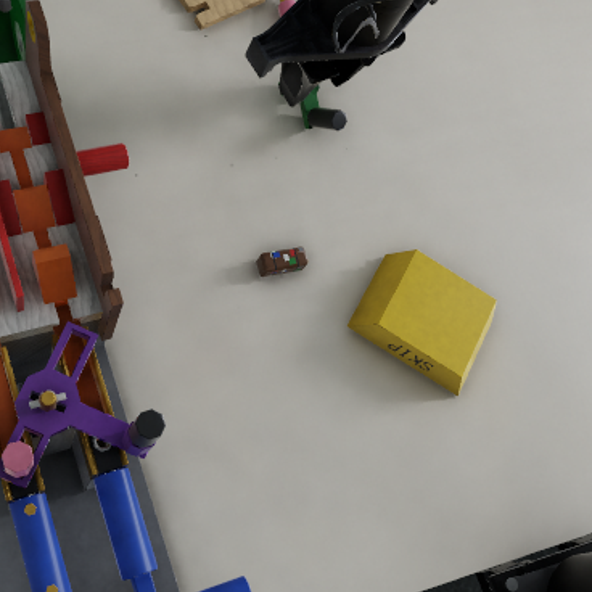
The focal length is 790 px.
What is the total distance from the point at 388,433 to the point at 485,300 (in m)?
0.13

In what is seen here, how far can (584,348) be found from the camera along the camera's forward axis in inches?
26.32

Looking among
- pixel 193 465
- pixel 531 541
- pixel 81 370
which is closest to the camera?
pixel 81 370

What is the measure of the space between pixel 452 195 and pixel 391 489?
0.25m

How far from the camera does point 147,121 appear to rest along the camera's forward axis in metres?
0.61

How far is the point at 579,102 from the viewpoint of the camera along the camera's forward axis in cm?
76.1

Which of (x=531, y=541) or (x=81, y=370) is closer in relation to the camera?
(x=81, y=370)

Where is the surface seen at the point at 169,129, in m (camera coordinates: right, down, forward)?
(-0.100, -0.130, 0.619)

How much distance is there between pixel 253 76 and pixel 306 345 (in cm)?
23.2

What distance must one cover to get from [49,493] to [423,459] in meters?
0.27

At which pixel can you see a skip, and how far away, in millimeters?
(390, 316), 589 millimeters

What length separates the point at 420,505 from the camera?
0.58 m

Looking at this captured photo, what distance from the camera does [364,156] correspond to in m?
0.67

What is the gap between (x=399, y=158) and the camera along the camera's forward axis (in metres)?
0.68

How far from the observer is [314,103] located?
649mm

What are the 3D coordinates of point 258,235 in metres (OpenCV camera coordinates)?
(-0.030, -0.046, 0.611)

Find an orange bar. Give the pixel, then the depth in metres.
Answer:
(49, 272), 0.446 metres

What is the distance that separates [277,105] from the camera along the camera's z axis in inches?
25.91
